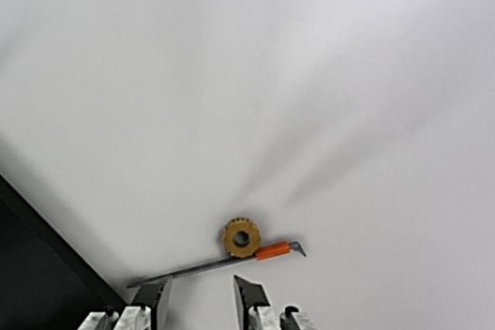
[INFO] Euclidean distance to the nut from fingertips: 5.0 cm
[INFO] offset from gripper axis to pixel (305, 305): Right: 8.1 cm, down: 4.1 cm
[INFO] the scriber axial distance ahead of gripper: 3.6 cm
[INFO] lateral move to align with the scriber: Right: 5.8 cm
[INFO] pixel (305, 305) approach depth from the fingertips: 4.9 cm
